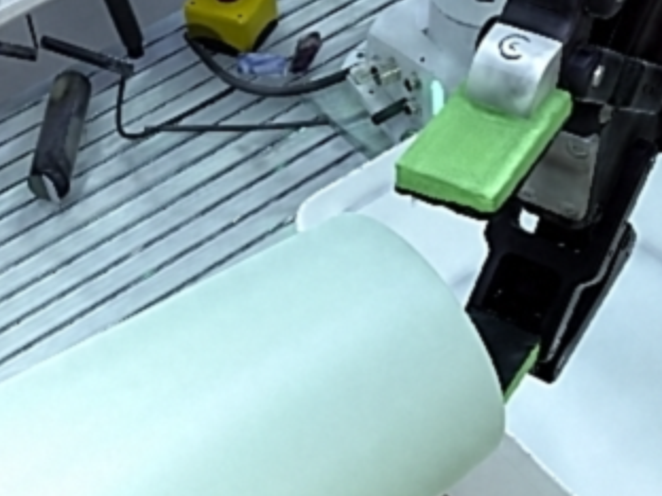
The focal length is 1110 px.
- estimated depth of the spot at pixel <506, 308>: 34cm
- straight-line distance the green cup at <225, 427> to the stop switch at <223, 5>: 96cm
- the spot at pixel <98, 109> depth (from camera): 112cm
- distance from camera to the stop switch at <223, 5>: 113cm
